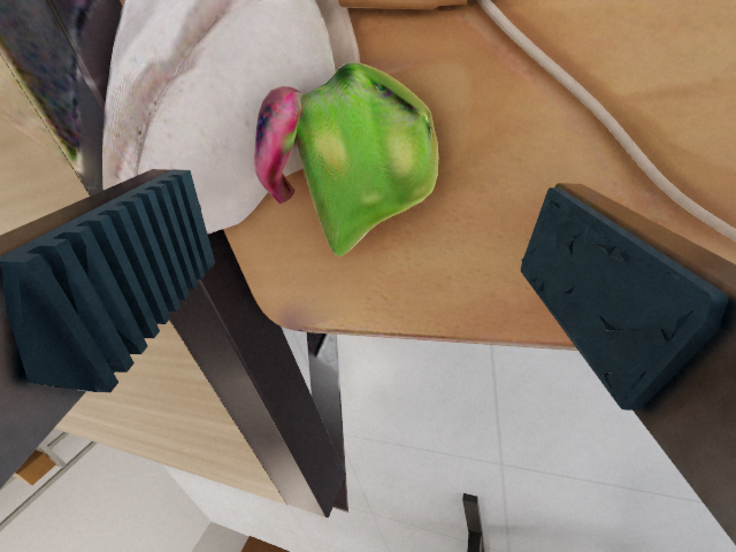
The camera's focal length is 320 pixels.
[request] Please determine how far apart the white charging cable at (492, 12) and the surface at (212, 145) are.
[reply] 118 mm.
[request] Tell me the distance from the viewpoint to the white charging cable at (492, 12).
[reply] 102 mm.
[request] How far off is the surface at (488, 409) from whoever took this picture?
[reply] 1247 mm.
[request] Can you tell how far the surface at (577, 446) is from the camera?
[reply] 1186 mm.
[request] whether the surface at (212, 145) is farther from the viewer than the surface at (176, 458)
[reply] No.
[request] What depth does the camera see the surface at (610, 21) at?
[reply] 97 mm.
